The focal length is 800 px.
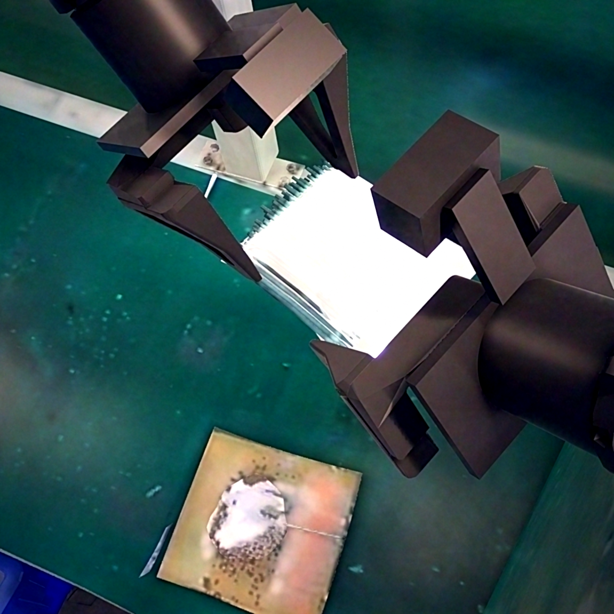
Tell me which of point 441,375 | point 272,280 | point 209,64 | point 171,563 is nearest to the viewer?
point 441,375

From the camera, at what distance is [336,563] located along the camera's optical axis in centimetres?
64.9

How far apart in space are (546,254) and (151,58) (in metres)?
0.191

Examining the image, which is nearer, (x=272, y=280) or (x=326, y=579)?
(x=272, y=280)

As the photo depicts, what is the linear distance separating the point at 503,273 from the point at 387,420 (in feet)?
0.265

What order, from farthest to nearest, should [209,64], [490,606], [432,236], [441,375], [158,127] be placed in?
[490,606]
[158,127]
[209,64]
[441,375]
[432,236]

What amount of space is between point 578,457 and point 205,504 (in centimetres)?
30.7

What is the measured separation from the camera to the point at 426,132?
0.908 feet

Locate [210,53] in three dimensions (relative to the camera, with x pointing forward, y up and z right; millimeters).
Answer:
(331, 105, -40)

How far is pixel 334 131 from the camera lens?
41.8 centimetres

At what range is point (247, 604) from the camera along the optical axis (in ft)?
2.110

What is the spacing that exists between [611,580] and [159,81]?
306 millimetres

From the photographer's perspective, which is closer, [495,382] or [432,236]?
[432,236]

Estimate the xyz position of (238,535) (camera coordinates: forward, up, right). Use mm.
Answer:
(661, -190, -57)

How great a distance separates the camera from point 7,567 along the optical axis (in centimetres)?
98.7

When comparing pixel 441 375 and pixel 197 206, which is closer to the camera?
pixel 441 375

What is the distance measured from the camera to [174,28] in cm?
34.8

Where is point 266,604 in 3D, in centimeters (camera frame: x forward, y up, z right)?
(64.2, -24.0, -3.2)

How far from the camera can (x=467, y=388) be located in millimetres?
315

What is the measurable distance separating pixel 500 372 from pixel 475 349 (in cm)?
1.3

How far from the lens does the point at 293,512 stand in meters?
0.668

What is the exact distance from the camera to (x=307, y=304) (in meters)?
0.419

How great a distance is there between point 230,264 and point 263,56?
142 mm
